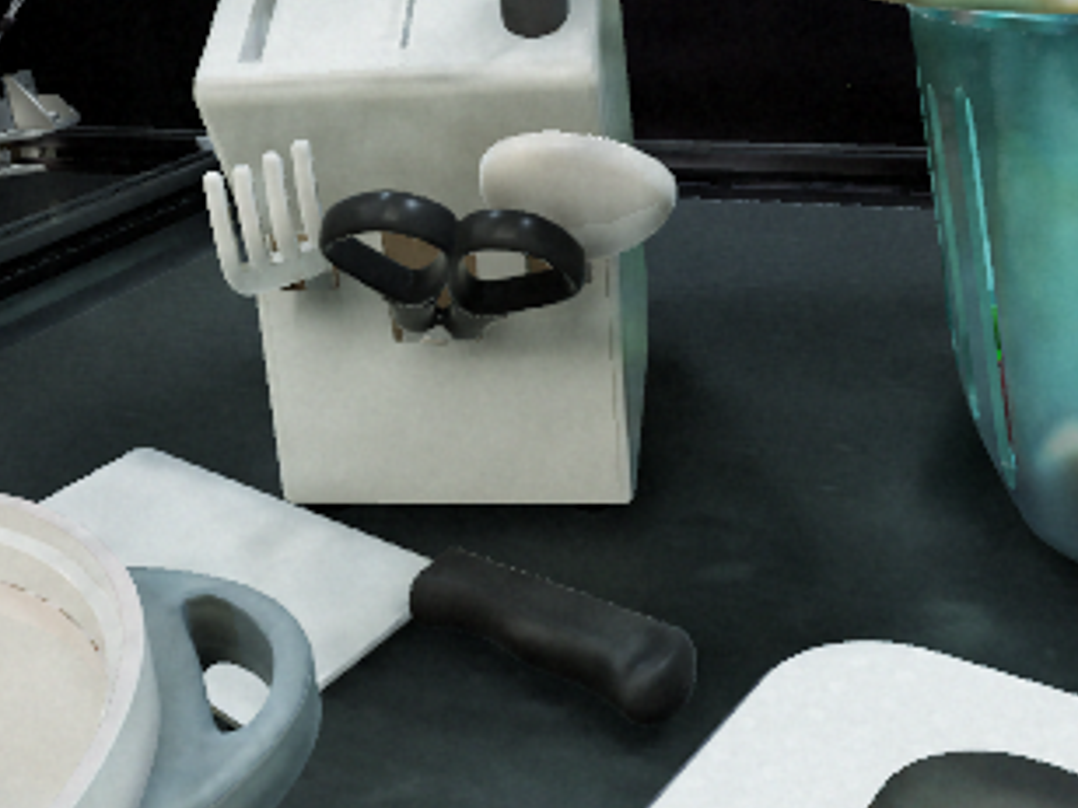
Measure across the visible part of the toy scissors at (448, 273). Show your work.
Physical size ≈ 4.4 cm
Opposite edges: (322, 253), (577, 294)
Size in the image = √((577 − 322)² + (294 − 253)²) = 258 px
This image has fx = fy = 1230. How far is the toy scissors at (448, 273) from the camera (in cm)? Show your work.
Distance = focal length × physical size / size in the image = 1230 × 4.4 / 258 = 21.0 cm
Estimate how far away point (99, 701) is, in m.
0.162
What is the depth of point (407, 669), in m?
0.222
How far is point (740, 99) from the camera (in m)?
0.503
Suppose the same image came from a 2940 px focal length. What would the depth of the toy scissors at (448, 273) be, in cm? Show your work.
Distance = focal length × physical size / size in the image = 2940 × 4.4 / 258 = 50.1 cm
